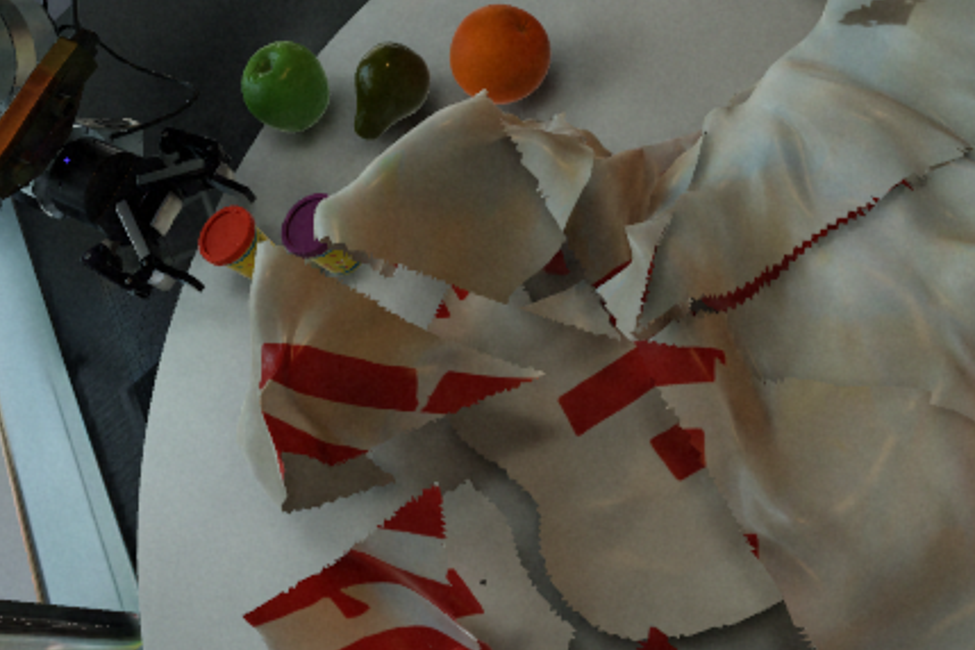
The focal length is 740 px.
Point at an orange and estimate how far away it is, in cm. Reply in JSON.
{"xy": [489, 39], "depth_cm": 54.5}
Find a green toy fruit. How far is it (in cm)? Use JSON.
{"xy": [271, 80], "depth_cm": 64.1}
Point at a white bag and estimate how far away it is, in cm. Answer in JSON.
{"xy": [844, 396], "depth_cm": 31.6}
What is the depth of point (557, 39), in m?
0.60
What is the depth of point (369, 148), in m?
0.65
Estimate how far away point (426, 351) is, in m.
0.43
